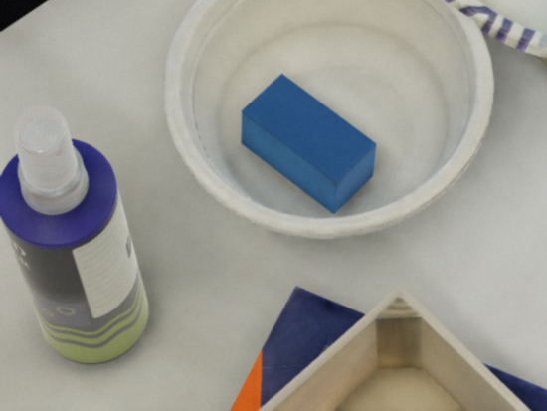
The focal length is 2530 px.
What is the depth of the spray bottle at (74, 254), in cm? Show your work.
Real size ≈ 5.0 cm
Endpoints: (19, 269), (132, 239)
Size in pixels = √((132 − 19)² + (269 − 239)²) = 117 px
Distance = focal length × real size / size in pixels = 2530 × 5.0 / 117 = 108.1 cm
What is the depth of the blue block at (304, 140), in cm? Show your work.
Real size ≈ 6.7 cm
Endpoints: (252, 100), (362, 185)
Size in pixels = √((362 − 252)² + (185 − 100)²) = 139 px
Distance = focal length × real size / size in pixels = 2530 × 6.7 / 139 = 121.9 cm
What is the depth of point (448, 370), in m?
1.102
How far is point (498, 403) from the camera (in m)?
1.075
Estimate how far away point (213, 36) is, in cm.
121.4
